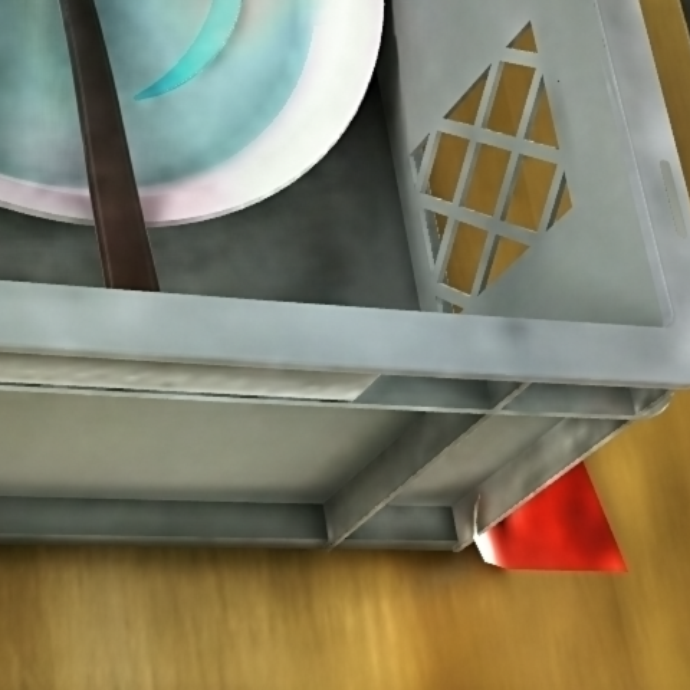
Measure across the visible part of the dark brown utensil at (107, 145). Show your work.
Actual span ≈ 1.3 cm
Edges: (83, 151), (127, 141)
Span in pixels = √((127 − 83)² + (151 − 141)²) = 45 px
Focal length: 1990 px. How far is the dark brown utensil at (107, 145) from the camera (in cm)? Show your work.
Distance from the camera = focal length × actual span ÷ span in pixels = 1990 × 1.3 ÷ 45 = 57.5 cm
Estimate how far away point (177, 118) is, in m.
0.580
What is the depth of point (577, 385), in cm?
48.3
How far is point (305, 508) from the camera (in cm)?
54.5
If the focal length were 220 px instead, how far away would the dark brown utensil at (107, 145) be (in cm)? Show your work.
Distance from the camera = focal length × actual span ÷ span in pixels = 220 × 1.3 ÷ 45 = 6.4 cm
